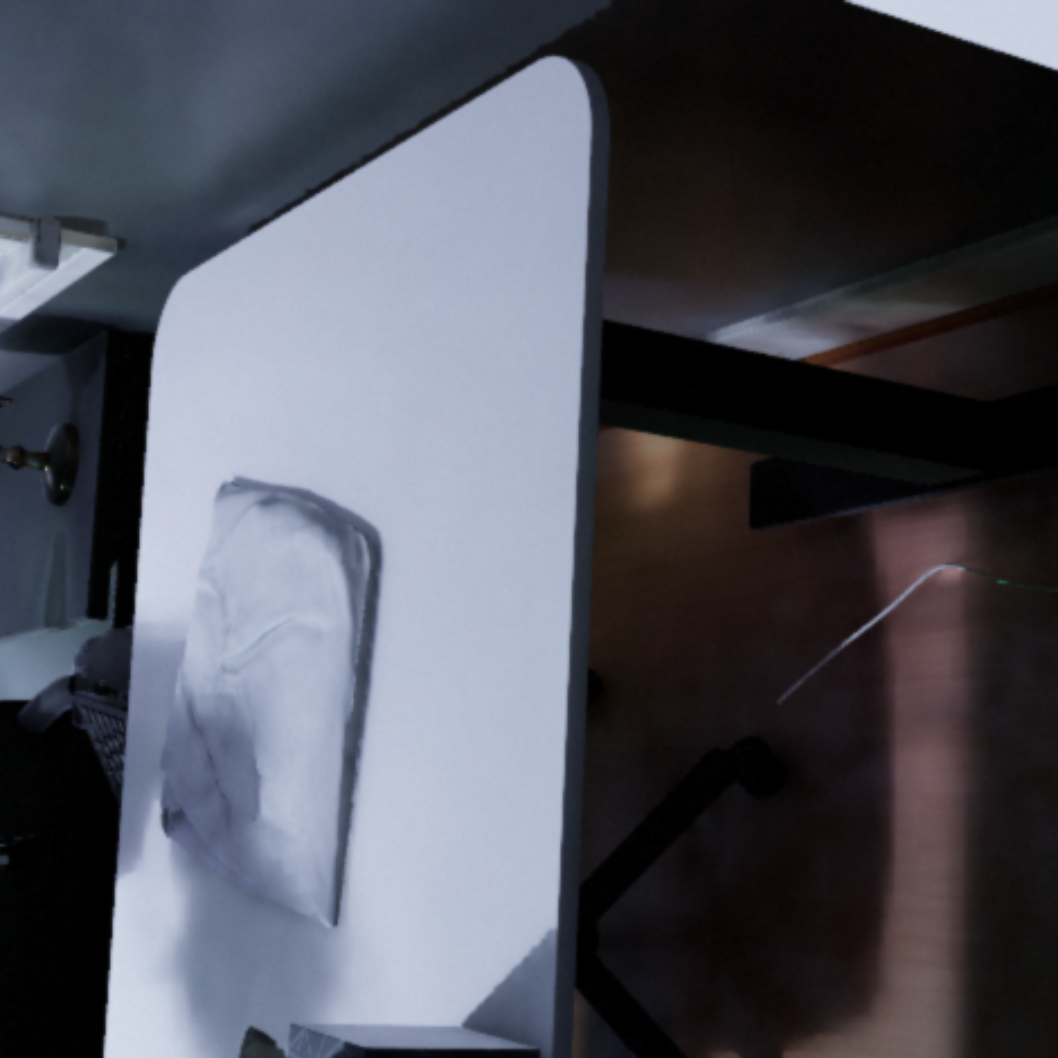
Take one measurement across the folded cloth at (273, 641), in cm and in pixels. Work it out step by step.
Actual size ≈ 32.4 cm
Opposite edges: (243, 889), (291, 495)
Size in the image = √((291 - 243)² + (889 - 495)²) = 397 px
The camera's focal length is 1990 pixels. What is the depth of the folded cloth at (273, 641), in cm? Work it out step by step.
Depth = focal length · actual size / size in the image = 1990 · 32.4 / 397 = 162.4 cm
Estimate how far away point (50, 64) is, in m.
1.57
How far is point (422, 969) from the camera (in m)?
1.39
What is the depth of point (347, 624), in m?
1.51
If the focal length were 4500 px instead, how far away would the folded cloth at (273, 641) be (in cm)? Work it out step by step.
Depth = focal length · actual size / size in the image = 4500 · 32.4 / 397 = 367.3 cm
